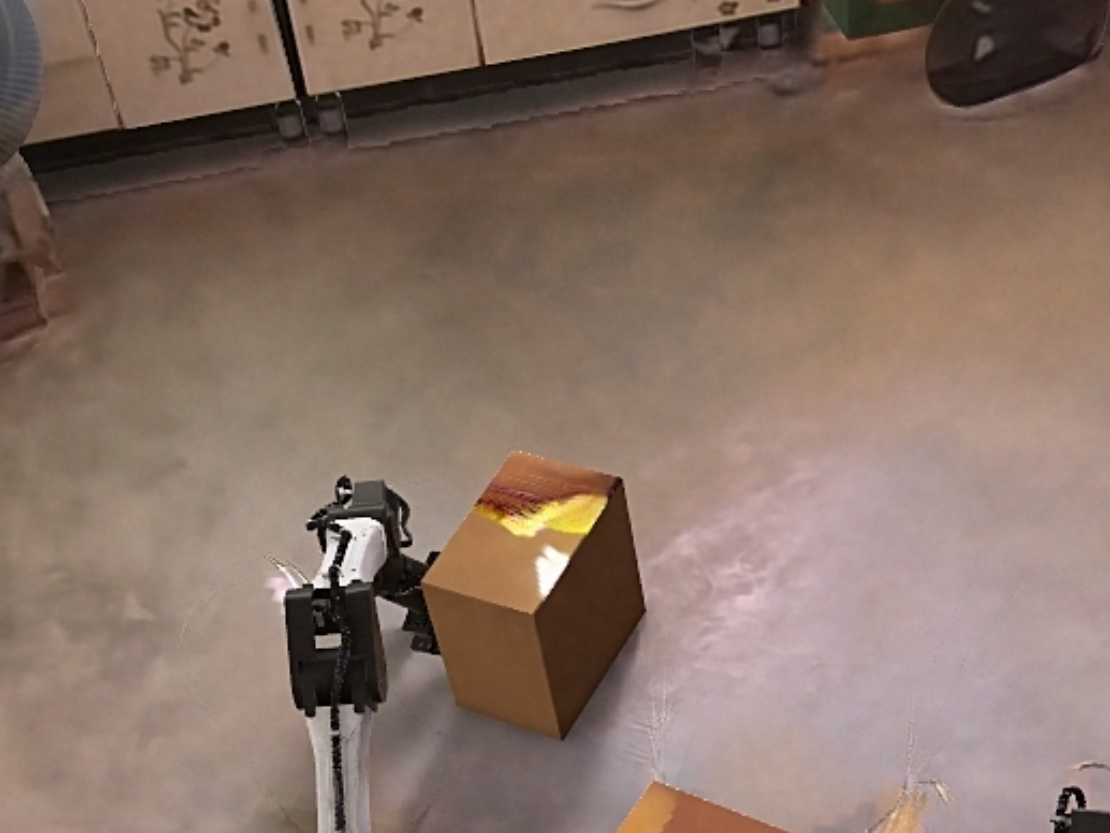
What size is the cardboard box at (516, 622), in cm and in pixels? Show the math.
Real span ≈ 32.9 cm
Edges: (462, 708), (611, 474)
Span in the image = √((611 − 462)² + (708 − 474)²) = 277 px
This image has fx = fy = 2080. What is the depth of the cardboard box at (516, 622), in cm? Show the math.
Distance = focal length × real span ÷ span in the image = 2080 × 32.9 ÷ 277 = 247.0 cm
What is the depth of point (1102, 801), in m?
2.224
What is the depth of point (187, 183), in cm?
333.2
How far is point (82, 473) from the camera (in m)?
2.862
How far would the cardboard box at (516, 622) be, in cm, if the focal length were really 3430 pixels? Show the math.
Distance = focal length × real span ÷ span in the image = 3430 × 32.9 ÷ 277 = 407.4 cm
